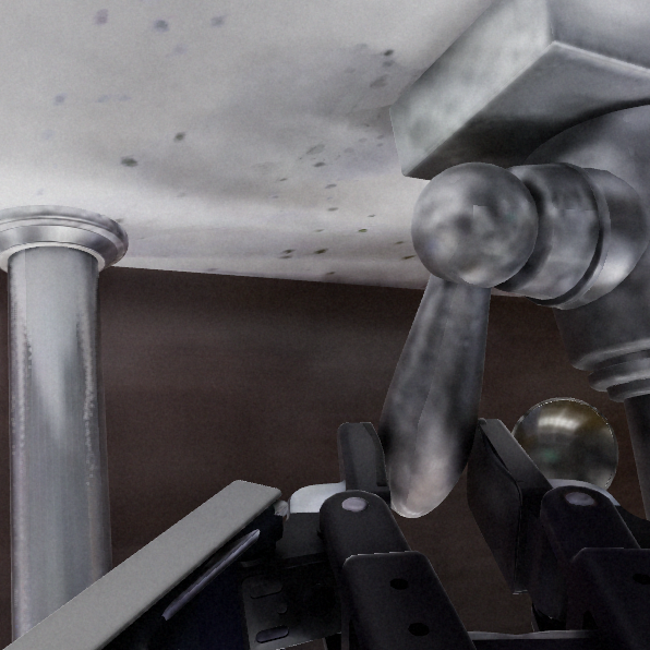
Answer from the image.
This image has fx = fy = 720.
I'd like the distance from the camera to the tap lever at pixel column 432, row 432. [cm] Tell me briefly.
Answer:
Approximately 15.2 centimetres.
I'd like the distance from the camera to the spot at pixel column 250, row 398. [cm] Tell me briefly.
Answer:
Approximately 25.9 centimetres.
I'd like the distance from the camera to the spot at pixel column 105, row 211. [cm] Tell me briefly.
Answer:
Approximately 21.0 centimetres.
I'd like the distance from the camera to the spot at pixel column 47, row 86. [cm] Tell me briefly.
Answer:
Approximately 15.4 centimetres.
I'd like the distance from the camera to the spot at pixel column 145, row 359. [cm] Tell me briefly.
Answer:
Approximately 24.5 centimetres.
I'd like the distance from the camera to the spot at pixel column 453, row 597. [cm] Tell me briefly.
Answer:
Approximately 27.4 centimetres.
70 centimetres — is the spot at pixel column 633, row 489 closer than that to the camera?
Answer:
yes
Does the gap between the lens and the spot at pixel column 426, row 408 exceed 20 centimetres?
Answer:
no
